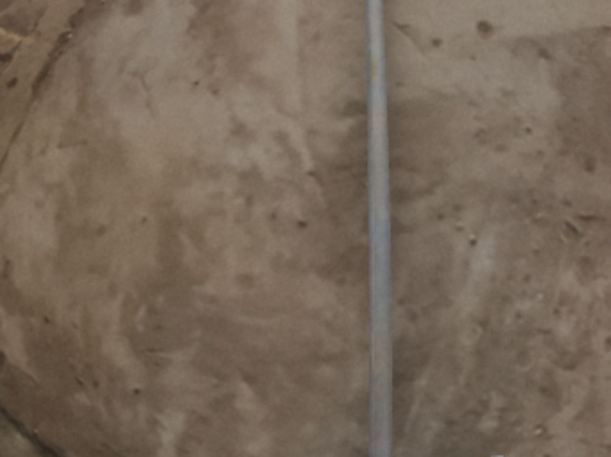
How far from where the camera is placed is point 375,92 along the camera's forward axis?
0.242 metres

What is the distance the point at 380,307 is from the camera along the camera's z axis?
0.217 meters

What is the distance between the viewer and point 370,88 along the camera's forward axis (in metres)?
0.244

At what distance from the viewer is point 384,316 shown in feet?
0.710

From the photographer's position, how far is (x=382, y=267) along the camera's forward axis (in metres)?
0.221

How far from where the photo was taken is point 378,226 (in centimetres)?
22.6

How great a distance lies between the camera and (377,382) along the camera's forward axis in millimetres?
210

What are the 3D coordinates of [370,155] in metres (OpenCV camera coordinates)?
(0.033, -0.038, 0.237)

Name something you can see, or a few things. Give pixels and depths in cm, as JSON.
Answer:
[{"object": "long grey rod", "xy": [384, 382], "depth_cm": 20.9}]

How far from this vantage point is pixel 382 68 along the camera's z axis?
24.6 centimetres

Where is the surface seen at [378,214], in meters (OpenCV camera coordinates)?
(0.036, -0.007, 0.227)
